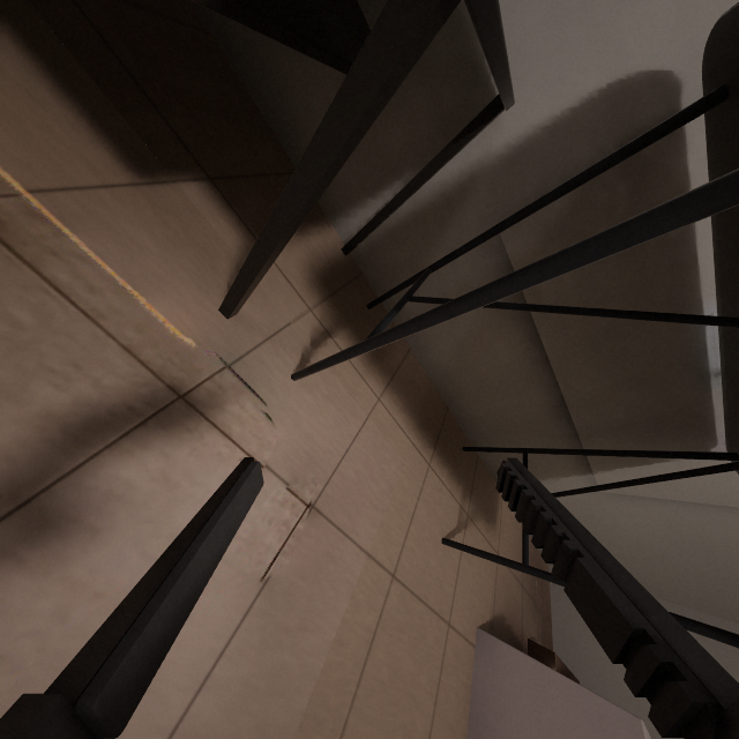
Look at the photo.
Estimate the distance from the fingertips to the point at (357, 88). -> 12.4 inches
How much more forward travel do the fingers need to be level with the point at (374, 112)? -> 8.3 inches
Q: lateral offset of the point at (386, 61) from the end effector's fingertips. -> right by 0.4 inches
